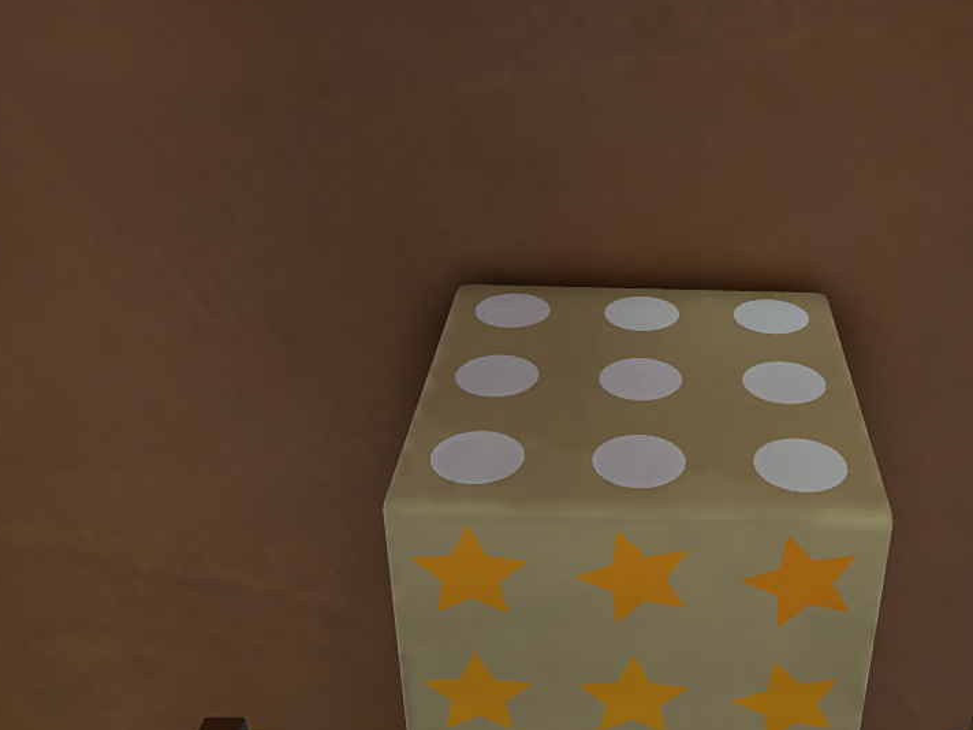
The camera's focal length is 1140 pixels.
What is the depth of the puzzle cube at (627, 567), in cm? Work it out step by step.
Physical span ≈ 5.2 cm
Edges: (388, 562), (883, 574)
Span in pixels = sqrt((883 - 388)^2 + (574 - 562)^2) = 495 px
Distance = focal length * physical span / span in pixels = 1140 * 5.2 / 495 = 12.0 cm
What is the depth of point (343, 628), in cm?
19.4
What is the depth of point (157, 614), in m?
0.194
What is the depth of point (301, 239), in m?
0.160
